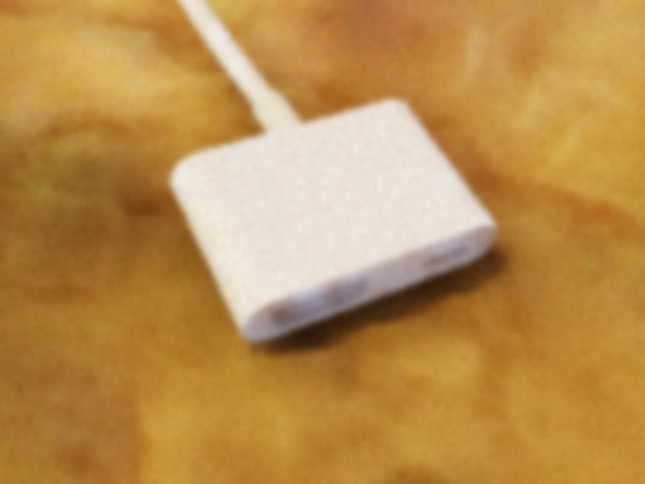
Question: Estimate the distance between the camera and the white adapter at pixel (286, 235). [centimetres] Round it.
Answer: 10 centimeters, roughly.

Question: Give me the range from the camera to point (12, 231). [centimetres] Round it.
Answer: Approximately 11 centimeters.

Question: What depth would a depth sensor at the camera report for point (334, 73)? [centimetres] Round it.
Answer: It's roughly 14 centimeters from the lens.

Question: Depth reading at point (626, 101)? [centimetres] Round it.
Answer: Maybe 13 centimeters.

